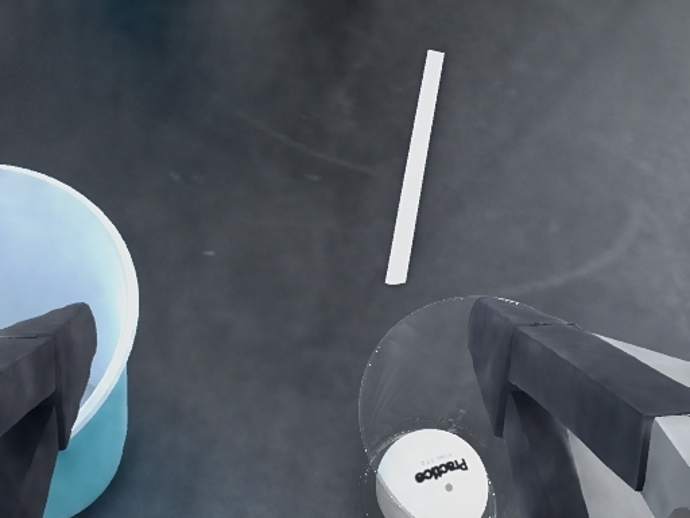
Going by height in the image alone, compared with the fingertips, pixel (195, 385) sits lower.
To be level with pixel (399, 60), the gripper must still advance 28 cm.
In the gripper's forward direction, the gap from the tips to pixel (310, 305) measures 15 cm.
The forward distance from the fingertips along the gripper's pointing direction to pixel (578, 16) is 31 cm.
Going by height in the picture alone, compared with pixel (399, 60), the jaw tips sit lower.
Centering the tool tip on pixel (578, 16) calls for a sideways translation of 17 cm to the right.
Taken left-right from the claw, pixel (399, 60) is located 6 cm to the right.
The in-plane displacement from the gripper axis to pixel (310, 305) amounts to 1 cm to the right and 9 cm down.
